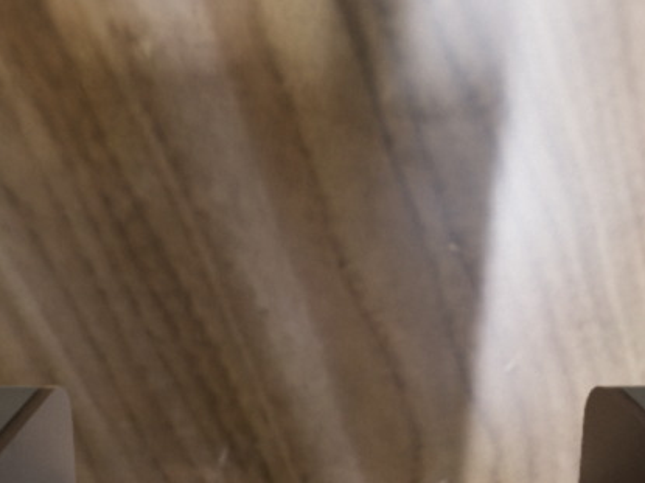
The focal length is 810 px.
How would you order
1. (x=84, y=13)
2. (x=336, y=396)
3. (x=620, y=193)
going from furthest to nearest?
(x=336, y=396) → (x=620, y=193) → (x=84, y=13)

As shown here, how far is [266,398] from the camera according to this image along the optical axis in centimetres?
19.1

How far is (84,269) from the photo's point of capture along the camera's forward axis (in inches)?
6.81

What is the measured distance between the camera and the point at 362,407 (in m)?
0.193

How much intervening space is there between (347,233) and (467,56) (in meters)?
0.043

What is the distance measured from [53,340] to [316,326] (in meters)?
0.060

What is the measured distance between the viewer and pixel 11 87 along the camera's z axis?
15.3 centimetres

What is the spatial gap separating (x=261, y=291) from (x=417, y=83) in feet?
0.184

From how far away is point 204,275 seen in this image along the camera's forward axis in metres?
0.174

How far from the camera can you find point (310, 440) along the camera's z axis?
198mm

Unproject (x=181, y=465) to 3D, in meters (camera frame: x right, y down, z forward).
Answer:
(-0.035, 0.056, 0.201)

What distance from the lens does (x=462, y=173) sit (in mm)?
164

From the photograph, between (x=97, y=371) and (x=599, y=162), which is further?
(x=97, y=371)

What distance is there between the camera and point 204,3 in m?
0.147

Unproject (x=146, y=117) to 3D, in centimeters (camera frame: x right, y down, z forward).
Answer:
(-3.4, -2.4, 15.7)

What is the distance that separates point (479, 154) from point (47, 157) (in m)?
0.086

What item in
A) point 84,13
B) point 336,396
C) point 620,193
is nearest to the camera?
point 84,13

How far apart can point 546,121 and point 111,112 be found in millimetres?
85

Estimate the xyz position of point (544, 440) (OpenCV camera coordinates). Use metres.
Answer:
(0.054, 0.049, 0.199)

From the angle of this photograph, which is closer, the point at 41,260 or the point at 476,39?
the point at 476,39

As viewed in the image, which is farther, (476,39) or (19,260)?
(19,260)

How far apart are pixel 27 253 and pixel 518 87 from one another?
10.6 centimetres

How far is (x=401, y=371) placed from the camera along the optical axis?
18.8 centimetres
